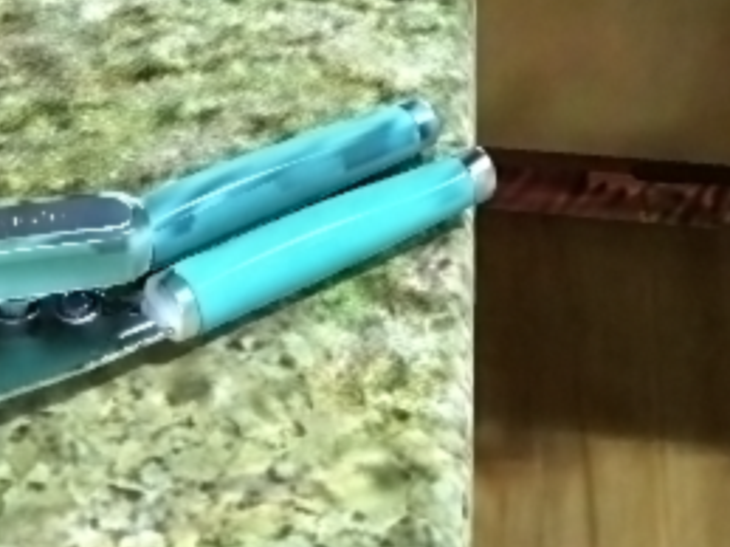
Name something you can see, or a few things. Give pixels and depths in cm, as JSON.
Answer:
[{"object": "teal can opener", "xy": [15, 269], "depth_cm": 71.3}]

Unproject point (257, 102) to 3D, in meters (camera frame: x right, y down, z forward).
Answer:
(-0.038, -0.061, 0.837)

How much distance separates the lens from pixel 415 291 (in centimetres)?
77.8

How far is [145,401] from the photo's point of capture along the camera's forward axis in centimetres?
73.3

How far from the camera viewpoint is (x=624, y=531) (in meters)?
1.815

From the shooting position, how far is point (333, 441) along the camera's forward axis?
73.0 cm

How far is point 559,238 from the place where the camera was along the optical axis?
2.034 metres

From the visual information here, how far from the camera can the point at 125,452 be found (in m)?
0.718

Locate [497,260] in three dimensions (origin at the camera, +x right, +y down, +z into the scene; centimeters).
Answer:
(11.1, -1.0, 200.8)

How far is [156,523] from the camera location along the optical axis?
27.56 inches

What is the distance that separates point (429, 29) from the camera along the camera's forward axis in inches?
34.39
